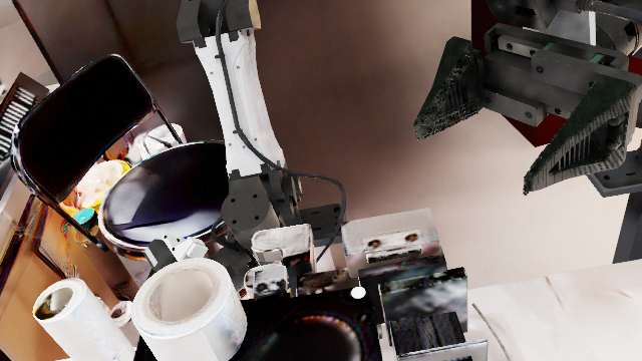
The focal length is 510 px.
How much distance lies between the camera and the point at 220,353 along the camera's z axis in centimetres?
30.2

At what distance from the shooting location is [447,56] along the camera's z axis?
0.39 metres

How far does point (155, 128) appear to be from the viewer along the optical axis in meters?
1.52

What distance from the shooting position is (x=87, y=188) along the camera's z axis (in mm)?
1459

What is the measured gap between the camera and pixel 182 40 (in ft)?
2.02

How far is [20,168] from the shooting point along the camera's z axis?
1.05 metres

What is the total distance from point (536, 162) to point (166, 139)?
4.237ft

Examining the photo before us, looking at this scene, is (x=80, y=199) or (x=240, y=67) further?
(x=80, y=199)

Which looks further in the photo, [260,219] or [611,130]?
[260,219]

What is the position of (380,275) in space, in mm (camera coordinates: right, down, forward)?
(40, 64, 345)

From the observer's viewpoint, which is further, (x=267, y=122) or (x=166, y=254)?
(x=267, y=122)

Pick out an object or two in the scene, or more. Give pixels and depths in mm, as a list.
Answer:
- thin white roll (79, 322): 497 mm
- white tape roll (210, 306): 293 mm
- black stool (61, 125): 1103 mm

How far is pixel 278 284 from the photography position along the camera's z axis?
362mm

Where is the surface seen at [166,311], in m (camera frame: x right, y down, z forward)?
(-0.098, 0.083, 0.322)

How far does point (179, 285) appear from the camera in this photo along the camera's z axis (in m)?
0.32

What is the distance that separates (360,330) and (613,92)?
0.681 ft

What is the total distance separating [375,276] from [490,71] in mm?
187
